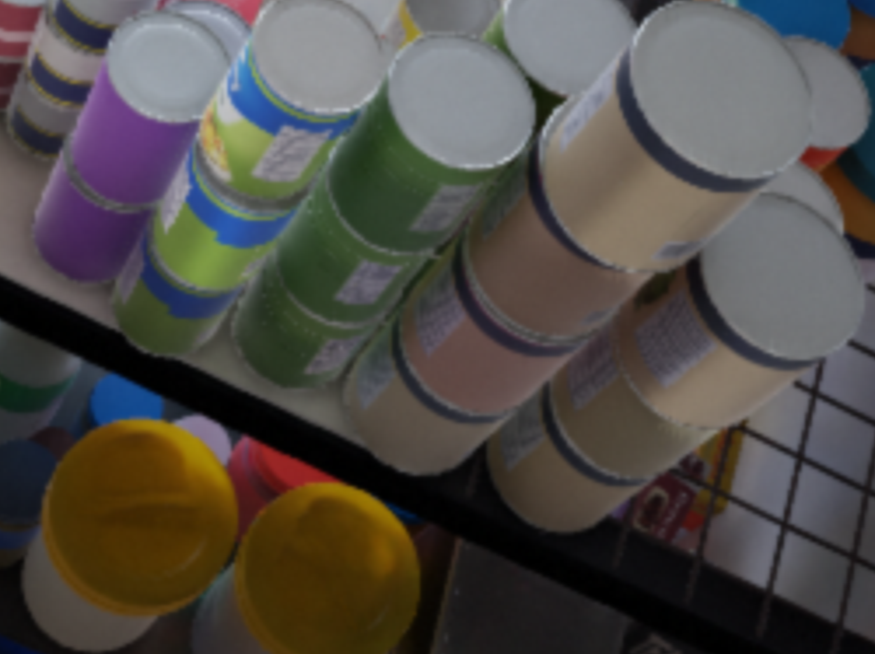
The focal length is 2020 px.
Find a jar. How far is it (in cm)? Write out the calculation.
Location: (327, 575)
Edge pixels: (234, 578), (420, 578)
Apparent size = 420 - 234 = 186 px
Actual size ≈ 16.8 cm
Depth = focal length * actual size / apparent size = 2020 * 16.8 / 186 = 182.5 cm
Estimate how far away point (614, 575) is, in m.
1.365
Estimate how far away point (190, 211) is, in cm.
117.9
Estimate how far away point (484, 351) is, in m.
1.186
